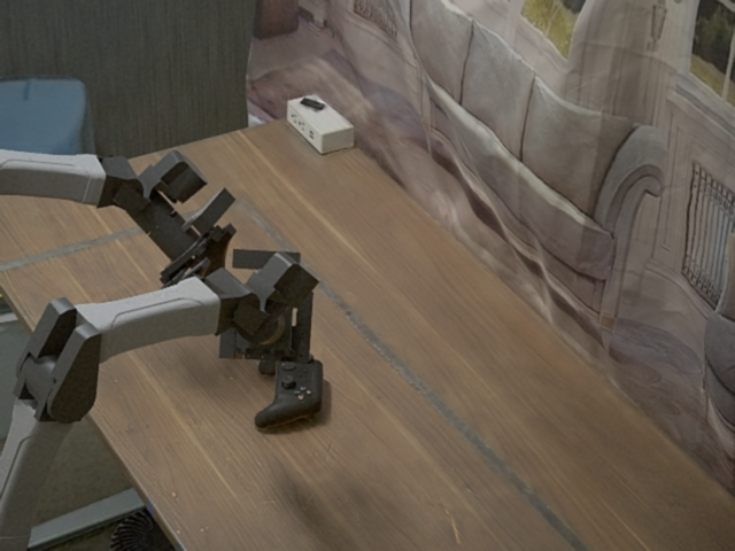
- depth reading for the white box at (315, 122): 3.3 metres
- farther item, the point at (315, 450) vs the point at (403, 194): the point at (403, 194)
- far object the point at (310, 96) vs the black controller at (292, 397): the point at (310, 96)
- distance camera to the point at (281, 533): 2.5 metres
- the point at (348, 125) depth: 3.3 metres
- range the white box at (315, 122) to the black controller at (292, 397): 0.8 metres
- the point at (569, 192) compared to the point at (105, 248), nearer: the point at (569, 192)
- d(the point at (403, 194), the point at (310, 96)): 0.3 metres
